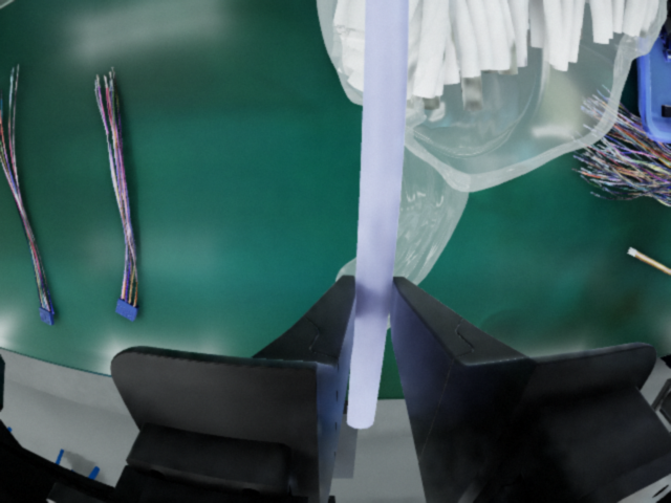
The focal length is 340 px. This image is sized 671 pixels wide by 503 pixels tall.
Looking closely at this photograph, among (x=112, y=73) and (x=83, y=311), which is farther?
(x=83, y=311)

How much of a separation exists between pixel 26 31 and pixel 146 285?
27.6cm

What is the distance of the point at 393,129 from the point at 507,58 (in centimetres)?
13.6

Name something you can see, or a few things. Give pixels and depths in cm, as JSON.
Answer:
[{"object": "wire harness", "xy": [661, 189], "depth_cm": 21.6}, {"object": "white sleeve tube", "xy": [388, 161], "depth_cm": 8.6}]

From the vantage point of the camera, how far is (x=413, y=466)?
1.531 metres

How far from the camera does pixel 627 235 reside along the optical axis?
25.1 centimetres

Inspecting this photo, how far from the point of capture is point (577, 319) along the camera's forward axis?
286mm

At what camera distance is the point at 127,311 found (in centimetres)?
27.3

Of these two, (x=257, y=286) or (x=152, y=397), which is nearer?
(x=152, y=397)

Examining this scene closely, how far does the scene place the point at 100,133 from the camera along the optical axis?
219 mm

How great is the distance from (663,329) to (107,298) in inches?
25.93

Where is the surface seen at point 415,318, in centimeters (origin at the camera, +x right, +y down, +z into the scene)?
(1.9, 1.6, 8.0)

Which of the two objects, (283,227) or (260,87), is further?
(283,227)

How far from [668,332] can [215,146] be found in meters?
0.580

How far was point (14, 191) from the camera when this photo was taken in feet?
0.750

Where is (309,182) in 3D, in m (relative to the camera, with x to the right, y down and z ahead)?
(-0.018, -0.048, 0.238)

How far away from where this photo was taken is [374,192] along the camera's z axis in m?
0.089

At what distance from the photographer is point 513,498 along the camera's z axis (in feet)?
0.118
